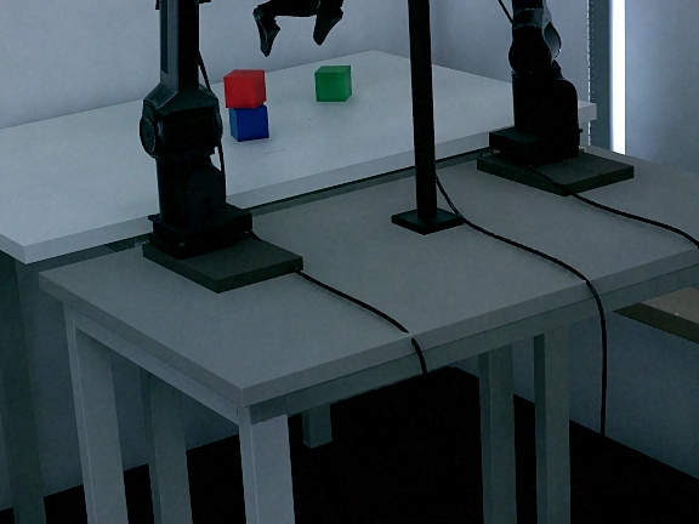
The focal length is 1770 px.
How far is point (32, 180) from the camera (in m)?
2.629
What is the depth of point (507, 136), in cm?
259.1
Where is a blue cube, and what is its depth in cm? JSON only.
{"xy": [254, 120], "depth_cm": 273.8}
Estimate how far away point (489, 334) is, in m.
2.133
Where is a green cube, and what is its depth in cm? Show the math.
Pixel: (334, 81)
Edge pixels: (315, 83), (351, 83)
Apparent size = 351 - 315 = 36 px
Actual size ≈ 6.3 cm
Depth = focal length × actual size / apparent size = 1770 × 6.3 / 36 = 309.8 cm
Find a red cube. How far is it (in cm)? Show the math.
Pixel: (248, 92)
Edge pixels: (224, 88), (265, 88)
Apparent size = 265 - 224 = 41 px
Actual size ≈ 6.6 cm
Depth = focal length × actual size / apparent size = 1770 × 6.6 / 41 = 284.9 cm
